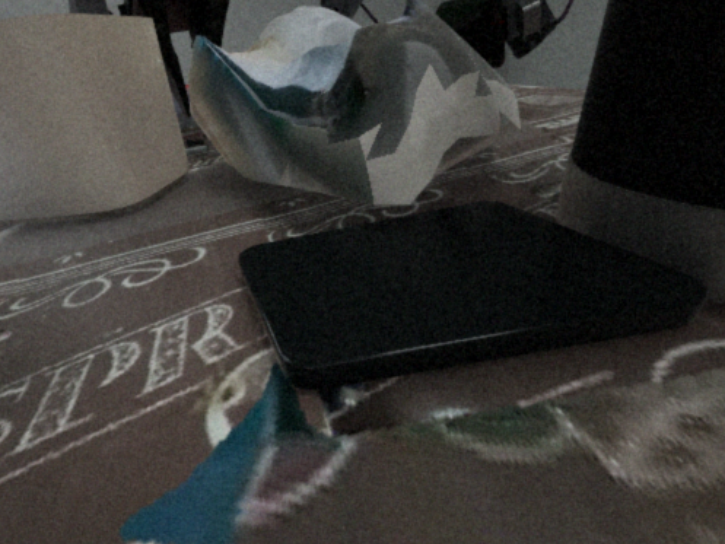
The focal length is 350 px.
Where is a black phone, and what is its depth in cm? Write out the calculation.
Pixel: (524, 258)
Endpoints: (261, 319), (637, 255)
Size in pixels = √((637 − 261)² + (319 − 255)²) = 381 px
Actual size ≈ 10.2 cm
Depth = focal length × actual size ÷ size in pixels = 350 × 10.2 ÷ 381 = 9.4 cm
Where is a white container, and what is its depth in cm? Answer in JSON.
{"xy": [8, 94], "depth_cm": 17.4}
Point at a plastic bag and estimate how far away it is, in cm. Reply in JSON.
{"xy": [308, 88], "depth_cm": 14.9}
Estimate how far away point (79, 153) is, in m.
0.19
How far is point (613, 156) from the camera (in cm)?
9.4
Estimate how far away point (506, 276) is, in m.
0.09
